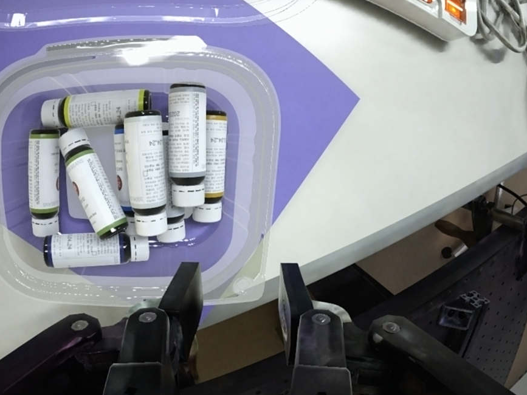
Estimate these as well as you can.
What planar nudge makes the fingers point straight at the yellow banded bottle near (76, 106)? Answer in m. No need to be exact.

0.11 left, 0.08 up

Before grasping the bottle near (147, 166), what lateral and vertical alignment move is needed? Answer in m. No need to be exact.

0.06 left, 0.04 up

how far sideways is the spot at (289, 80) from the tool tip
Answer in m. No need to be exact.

0.03 right

